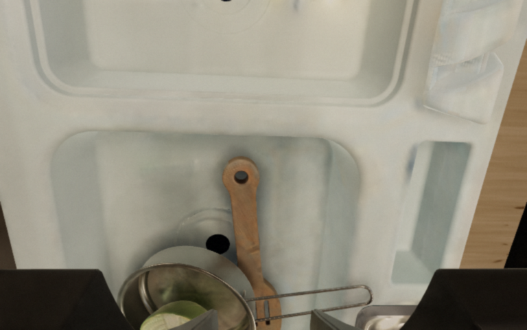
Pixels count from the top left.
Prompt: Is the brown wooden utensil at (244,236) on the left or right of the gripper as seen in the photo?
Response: Left.

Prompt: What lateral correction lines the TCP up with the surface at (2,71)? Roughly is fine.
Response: 5 inches to the left.

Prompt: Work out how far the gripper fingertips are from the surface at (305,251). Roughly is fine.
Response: Approximately 5 inches.

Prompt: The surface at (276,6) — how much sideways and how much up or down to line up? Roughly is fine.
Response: 0 inches to the right and 4 inches up.

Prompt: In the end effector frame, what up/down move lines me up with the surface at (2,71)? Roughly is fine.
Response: 4 inches up.

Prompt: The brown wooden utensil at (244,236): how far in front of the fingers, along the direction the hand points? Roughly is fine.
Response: Approximately 4 inches.

